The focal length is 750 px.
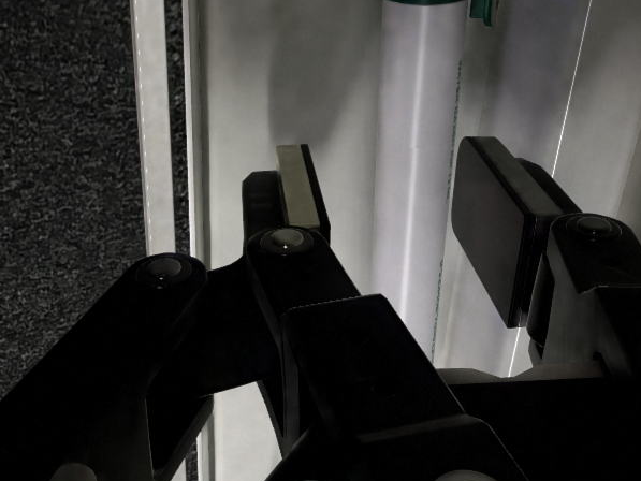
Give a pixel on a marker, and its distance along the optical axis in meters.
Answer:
(422, 135), 0.164 meters

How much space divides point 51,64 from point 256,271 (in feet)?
2.422

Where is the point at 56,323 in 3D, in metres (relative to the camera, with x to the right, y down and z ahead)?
(-0.325, 0.103, 0.904)

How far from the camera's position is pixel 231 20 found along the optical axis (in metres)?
0.150

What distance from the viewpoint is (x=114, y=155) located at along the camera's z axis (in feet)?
2.751

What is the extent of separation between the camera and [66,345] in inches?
3.57

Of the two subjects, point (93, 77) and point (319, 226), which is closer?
point (319, 226)

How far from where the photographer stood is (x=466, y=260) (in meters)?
0.203

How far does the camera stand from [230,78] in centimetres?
15.6

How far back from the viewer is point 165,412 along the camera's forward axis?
10.9 cm

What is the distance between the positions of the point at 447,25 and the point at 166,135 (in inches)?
19.88

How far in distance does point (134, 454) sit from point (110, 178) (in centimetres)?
79.5

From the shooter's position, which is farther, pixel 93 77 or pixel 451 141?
pixel 93 77

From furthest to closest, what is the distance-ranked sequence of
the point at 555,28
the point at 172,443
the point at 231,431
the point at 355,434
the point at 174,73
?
the point at 174,73 > the point at 231,431 > the point at 555,28 > the point at 172,443 > the point at 355,434

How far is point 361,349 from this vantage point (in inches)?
3.26

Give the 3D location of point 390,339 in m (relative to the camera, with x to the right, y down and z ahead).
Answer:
(0.008, 0.011, 0.084)

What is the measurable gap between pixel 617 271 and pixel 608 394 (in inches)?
0.99

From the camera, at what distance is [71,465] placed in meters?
0.075
